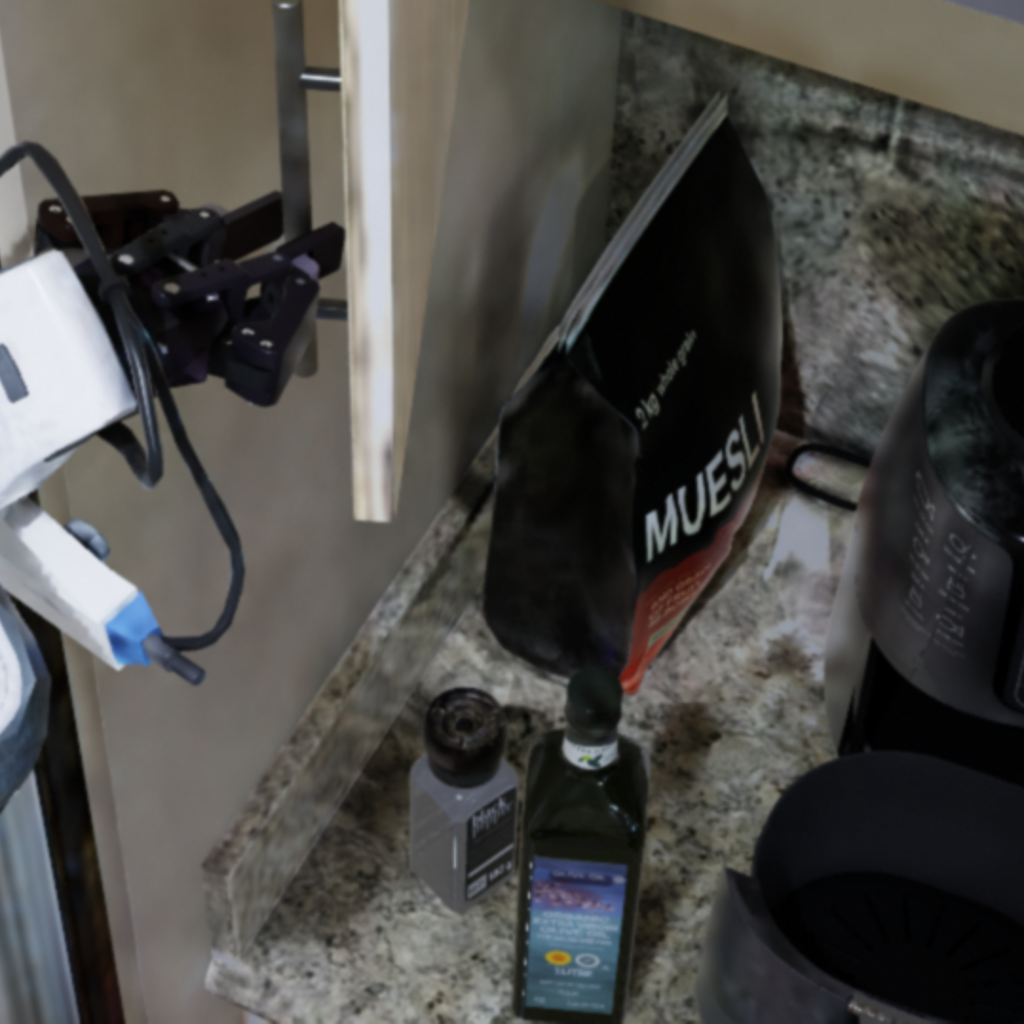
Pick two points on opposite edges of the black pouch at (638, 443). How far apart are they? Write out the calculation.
True size ~ 34.7 cm
Edge pixels: (505, 649), (774, 236)
Size in the image = sqrt((774 - 505)**2 + (649 - 236)**2) = 493 px
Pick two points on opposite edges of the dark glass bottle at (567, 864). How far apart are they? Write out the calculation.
True size ~ 7.2 cm
Edge pixels: (518, 860), (641, 871)
Size in the image = sqrt((641 - 518)**2 + (871 - 860)**2) = 123 px
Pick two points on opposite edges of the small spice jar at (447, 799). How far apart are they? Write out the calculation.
True size ~ 6.9 cm
Edge pixels: (410, 799), (518, 799)
Size in the image = 518 - 410 = 108 px
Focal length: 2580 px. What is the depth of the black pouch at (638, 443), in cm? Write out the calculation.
Depth = focal length * true size / size in the image = 2580 * 34.7 / 493 = 181.6 cm
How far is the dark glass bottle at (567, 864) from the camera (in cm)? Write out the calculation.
Depth = focal length * true size / size in the image = 2580 * 7.2 / 123 = 151.0 cm
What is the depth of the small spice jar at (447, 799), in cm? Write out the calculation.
Depth = focal length * true size / size in the image = 2580 * 6.9 / 108 = 164.8 cm
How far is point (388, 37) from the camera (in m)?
0.950
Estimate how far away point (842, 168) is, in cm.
177.9
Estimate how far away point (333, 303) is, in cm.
111.5
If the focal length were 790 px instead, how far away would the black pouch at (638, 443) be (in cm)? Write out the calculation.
Depth = focal length * true size / size in the image = 790 * 34.7 / 493 = 55.6 cm
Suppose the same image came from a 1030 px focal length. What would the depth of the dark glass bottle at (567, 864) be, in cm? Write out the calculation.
Depth = focal length * true size / size in the image = 1030 * 7.2 / 123 = 60.3 cm
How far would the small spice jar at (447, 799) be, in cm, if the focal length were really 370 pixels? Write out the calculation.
Depth = focal length * true size / size in the image = 370 * 6.9 / 108 = 23.6 cm
